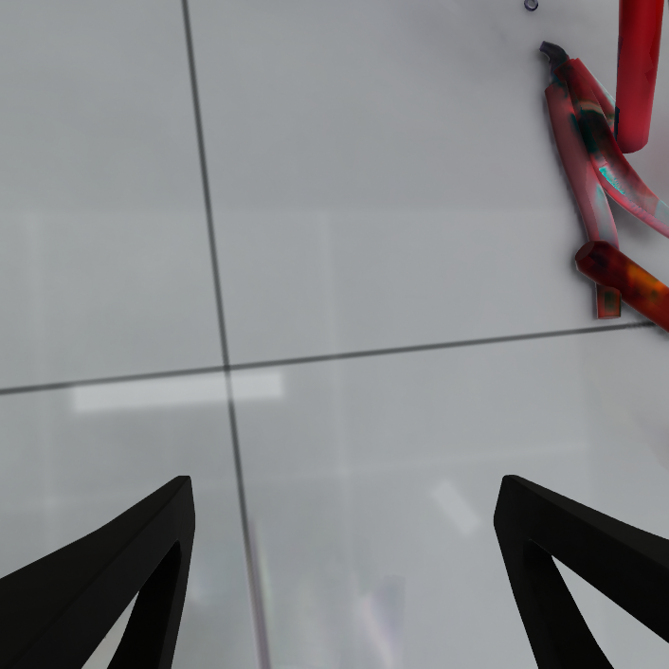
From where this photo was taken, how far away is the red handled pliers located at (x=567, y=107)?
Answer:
Approx. 43.0 cm.
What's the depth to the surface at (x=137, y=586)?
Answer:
Approx. 7.1 cm.
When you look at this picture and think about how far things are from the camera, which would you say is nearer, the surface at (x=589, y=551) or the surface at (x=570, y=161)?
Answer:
The surface at (x=589, y=551).
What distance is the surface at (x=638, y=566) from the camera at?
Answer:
Approx. 7.0 cm.
